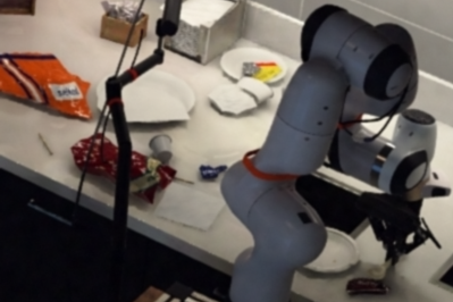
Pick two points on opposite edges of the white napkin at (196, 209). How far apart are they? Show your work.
Actual size ~ 12.0 cm
Endpoints: (162, 198), (216, 216)
Size in the image = sqrt((216 - 162)**2 + (216 - 198)**2) = 57 px
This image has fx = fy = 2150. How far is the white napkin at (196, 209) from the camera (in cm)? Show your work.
Depth = focal length * actual size / size in the image = 2150 * 12.0 / 57 = 452.6 cm
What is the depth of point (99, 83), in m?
4.726
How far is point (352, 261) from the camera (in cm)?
429.9
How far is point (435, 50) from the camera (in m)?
4.774
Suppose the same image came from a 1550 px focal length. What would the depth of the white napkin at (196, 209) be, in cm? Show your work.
Depth = focal length * actual size / size in the image = 1550 * 12.0 / 57 = 326.3 cm
